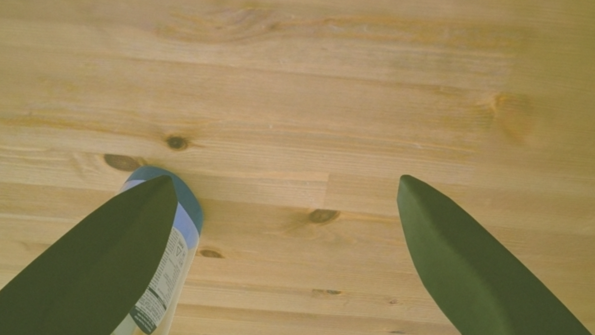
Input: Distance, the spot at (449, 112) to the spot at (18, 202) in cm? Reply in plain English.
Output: The distance separating the spot at (449, 112) and the spot at (18, 202) is roughly 41.6cm.
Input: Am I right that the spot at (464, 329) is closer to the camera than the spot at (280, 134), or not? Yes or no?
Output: Yes
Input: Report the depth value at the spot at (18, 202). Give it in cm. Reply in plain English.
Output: The scene depth at the spot at (18, 202) is 36.4cm.
